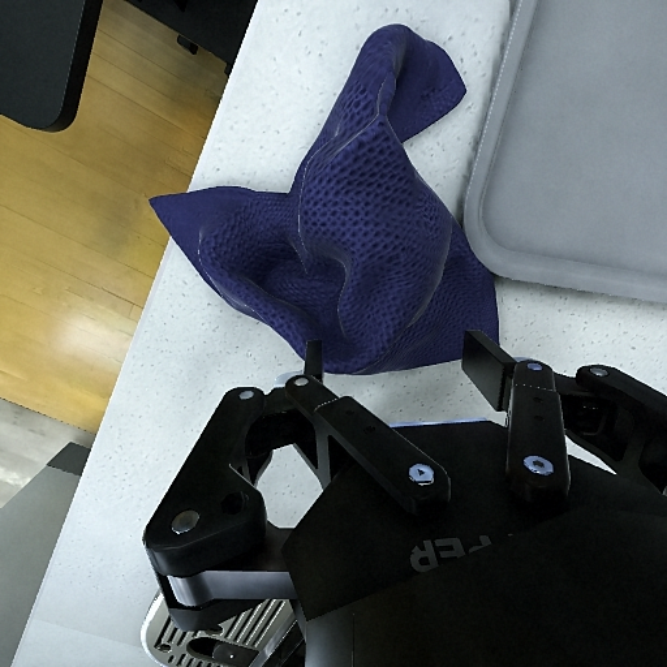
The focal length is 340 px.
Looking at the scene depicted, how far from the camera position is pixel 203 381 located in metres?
0.317

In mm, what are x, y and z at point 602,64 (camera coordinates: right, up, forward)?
(183, 183, 233)

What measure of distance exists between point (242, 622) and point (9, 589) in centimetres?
102.8

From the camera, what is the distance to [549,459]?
0.244 feet

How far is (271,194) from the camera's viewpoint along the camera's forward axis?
0.245m

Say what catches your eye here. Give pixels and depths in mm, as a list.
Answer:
- drip tray [275,644]: 373 mm
- navy blue towel [334,278]: 242 mm

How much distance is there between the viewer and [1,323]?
1180mm

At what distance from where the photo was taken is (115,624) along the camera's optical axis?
44.0 cm

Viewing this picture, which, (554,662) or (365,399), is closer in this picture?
(554,662)

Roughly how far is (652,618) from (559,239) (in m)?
0.305

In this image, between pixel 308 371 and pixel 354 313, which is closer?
pixel 308 371

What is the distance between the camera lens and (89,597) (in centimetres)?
42.0

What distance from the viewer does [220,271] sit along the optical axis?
22.5cm

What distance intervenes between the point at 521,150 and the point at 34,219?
4.448ft

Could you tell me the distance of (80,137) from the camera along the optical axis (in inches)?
38.80

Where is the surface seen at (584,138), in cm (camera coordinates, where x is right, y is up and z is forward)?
(18.2, 14.2, 24.9)

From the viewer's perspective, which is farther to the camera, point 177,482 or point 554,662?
point 177,482

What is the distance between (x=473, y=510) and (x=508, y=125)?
27.2cm
